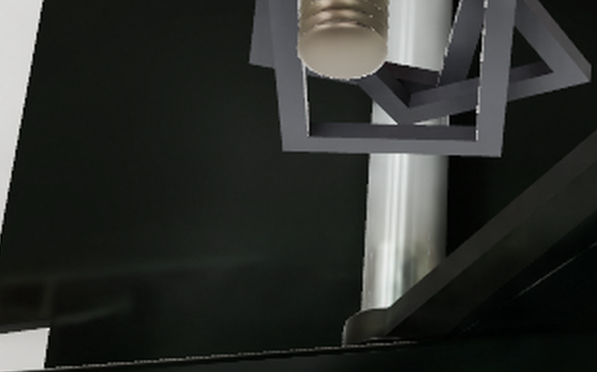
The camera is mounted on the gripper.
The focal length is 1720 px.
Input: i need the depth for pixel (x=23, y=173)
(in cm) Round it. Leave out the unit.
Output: 56
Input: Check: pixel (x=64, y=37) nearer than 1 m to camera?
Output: Yes
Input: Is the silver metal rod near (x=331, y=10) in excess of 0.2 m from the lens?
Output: No
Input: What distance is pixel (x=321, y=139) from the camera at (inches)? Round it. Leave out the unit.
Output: 7
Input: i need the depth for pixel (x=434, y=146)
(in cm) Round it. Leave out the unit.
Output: 17
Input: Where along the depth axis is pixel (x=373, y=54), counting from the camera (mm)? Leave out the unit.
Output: 135
